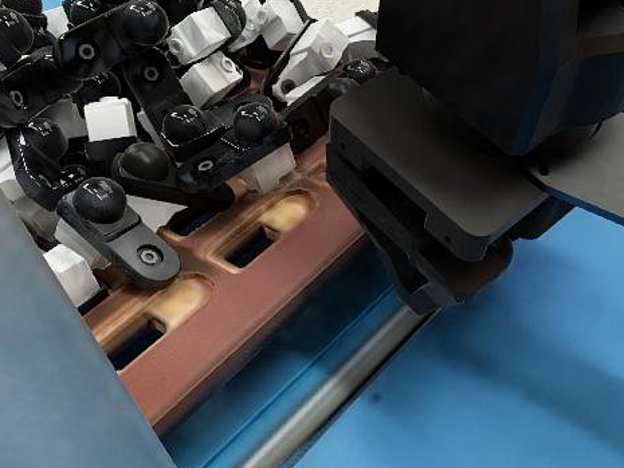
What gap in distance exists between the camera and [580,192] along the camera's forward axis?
196 millimetres

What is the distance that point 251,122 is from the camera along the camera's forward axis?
0.318 m

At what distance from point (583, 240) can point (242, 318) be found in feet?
0.528

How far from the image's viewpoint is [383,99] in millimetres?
220

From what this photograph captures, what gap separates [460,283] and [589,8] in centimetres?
8.7

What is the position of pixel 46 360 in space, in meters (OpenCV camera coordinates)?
(-0.048, 0.023, 0.138)

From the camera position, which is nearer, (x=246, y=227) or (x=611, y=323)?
(x=611, y=323)

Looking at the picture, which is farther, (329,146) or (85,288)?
(85,288)

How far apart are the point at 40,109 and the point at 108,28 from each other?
0.047m

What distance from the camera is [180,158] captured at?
0.334 m

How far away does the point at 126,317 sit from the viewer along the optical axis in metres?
0.295

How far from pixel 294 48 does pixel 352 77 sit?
0.033m

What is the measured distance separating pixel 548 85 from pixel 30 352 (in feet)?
0.394

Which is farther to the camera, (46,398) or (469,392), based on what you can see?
(469,392)

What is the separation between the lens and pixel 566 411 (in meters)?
0.262

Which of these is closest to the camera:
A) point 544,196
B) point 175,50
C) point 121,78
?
point 544,196

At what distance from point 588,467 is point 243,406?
0.136m

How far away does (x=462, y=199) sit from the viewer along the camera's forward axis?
198mm

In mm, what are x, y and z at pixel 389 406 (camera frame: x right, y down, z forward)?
(31, 68, 283)

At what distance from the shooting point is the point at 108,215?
0.295 m

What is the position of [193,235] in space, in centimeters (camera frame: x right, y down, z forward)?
(-5.1, 0.0, 32.5)

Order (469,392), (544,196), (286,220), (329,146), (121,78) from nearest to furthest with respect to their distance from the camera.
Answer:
(544,196)
(329,146)
(469,392)
(286,220)
(121,78)

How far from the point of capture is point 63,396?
0.471 feet
